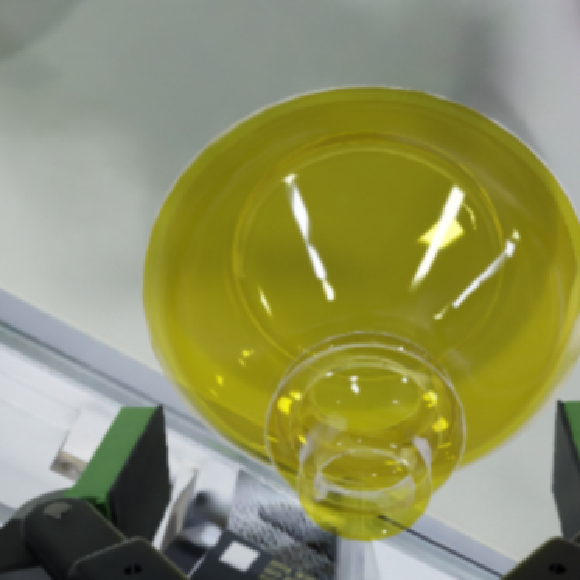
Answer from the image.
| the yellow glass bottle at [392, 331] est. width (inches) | 5.4 |
